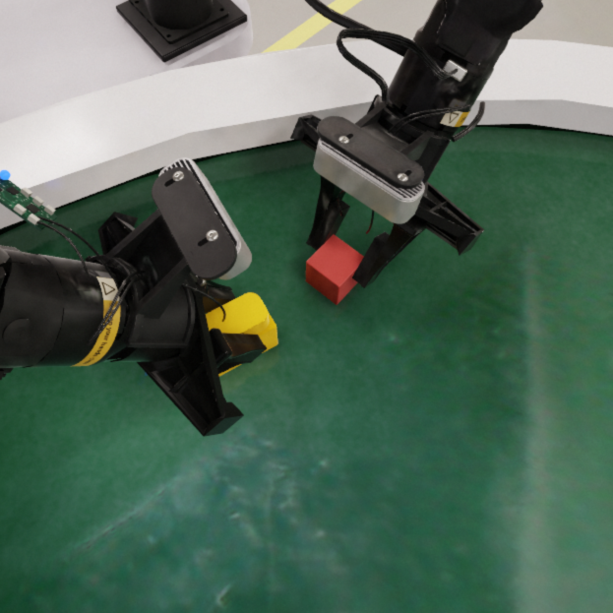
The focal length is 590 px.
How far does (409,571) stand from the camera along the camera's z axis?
1.379 feet

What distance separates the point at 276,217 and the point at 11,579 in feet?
1.129

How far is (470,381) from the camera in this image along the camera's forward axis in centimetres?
47.7

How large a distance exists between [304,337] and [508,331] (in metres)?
0.170

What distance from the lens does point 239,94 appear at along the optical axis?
543 mm

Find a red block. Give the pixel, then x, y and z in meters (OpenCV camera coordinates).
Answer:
(331, 257), at (0.020, -0.040, 0.480)

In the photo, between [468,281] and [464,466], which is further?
[468,281]

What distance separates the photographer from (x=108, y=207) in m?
0.537

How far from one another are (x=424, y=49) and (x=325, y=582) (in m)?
0.358

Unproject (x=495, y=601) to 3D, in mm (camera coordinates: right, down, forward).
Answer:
(130, 202, 414)

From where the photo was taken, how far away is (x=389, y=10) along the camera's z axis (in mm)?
1804

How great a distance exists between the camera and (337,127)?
36.7cm

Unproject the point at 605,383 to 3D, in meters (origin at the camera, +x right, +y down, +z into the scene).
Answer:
(0.241, 0.062, 0.479)

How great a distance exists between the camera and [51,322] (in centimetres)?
27.5

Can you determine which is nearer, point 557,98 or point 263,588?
point 263,588

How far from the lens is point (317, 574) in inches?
16.47

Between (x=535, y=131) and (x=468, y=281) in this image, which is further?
(x=535, y=131)

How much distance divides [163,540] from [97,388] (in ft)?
0.419
